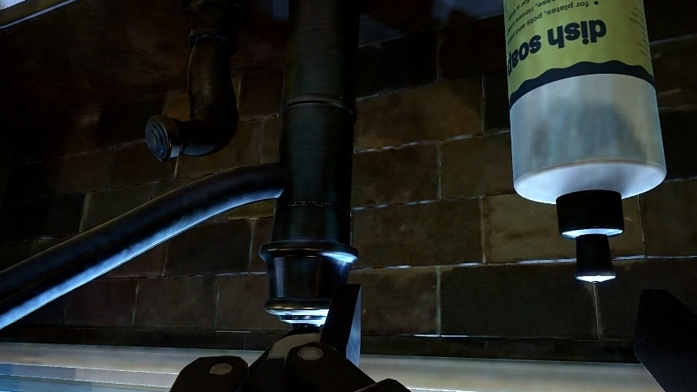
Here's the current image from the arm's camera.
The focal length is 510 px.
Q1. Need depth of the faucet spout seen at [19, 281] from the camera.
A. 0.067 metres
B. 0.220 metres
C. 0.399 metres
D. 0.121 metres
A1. B

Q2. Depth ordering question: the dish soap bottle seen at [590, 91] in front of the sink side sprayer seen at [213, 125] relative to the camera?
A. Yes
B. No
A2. A

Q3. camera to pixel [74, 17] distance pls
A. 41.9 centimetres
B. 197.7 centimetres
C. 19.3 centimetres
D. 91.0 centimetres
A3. A

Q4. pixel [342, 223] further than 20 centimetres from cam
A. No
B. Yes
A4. B

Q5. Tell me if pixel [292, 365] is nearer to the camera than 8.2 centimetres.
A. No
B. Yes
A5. A

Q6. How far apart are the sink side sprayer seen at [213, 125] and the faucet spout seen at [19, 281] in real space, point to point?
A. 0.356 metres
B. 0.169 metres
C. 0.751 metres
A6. B

